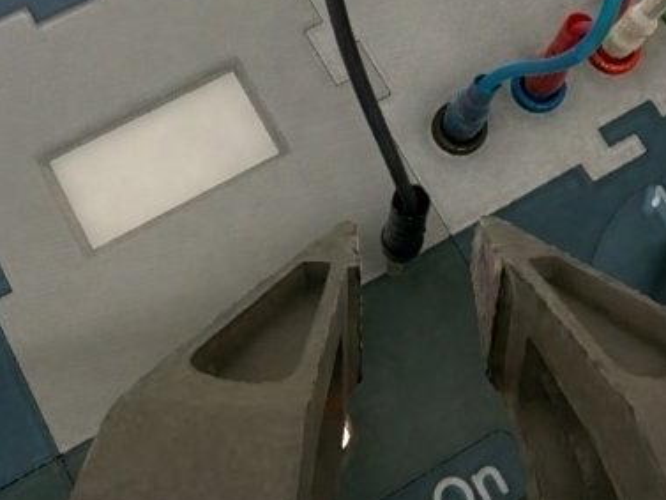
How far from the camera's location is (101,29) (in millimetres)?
199

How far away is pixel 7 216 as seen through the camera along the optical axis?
19.0 centimetres

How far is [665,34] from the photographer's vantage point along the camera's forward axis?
0.208 metres

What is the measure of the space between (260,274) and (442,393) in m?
0.049

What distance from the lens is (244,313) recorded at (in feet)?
0.343

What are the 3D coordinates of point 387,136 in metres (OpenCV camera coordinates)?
(0.009, -0.018, 0.128)

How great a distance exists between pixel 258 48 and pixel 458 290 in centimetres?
7.6

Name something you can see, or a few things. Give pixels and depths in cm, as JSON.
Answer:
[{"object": "blue wire", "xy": [580, 53], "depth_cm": 14.2}, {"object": "black wire plug", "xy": [405, 246], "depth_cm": 16.6}]

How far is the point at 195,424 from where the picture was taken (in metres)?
0.080

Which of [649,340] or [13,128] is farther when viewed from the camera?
[13,128]

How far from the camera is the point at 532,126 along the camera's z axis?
20.1 centimetres

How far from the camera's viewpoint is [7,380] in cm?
18.4

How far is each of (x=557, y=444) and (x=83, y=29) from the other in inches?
5.79

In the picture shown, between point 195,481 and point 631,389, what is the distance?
0.043 m

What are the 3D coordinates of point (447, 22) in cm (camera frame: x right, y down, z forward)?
(2.9, -5.8, 20.5)

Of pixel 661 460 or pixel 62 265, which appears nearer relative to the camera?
pixel 661 460

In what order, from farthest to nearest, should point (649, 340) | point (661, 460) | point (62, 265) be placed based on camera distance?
point (62, 265) → point (649, 340) → point (661, 460)

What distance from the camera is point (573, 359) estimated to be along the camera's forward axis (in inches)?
3.80
